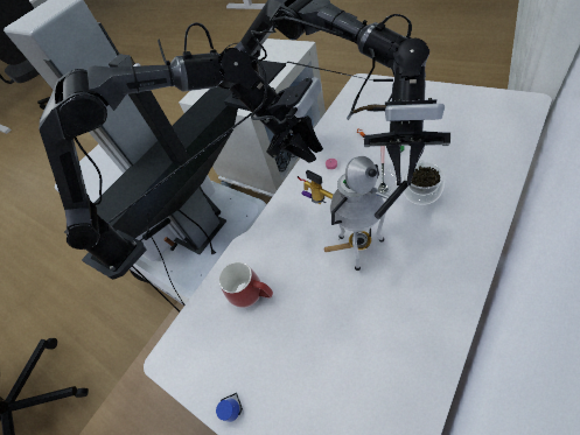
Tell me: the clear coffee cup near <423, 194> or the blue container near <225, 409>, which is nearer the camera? The nearer one is the blue container.
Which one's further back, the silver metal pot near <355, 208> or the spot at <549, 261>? The silver metal pot near <355, 208> is farther.
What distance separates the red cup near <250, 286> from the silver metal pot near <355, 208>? About 298 mm apart.
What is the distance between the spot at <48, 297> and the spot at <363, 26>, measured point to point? The distance is about 2161 mm.
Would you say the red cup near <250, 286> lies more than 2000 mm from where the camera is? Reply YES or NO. NO
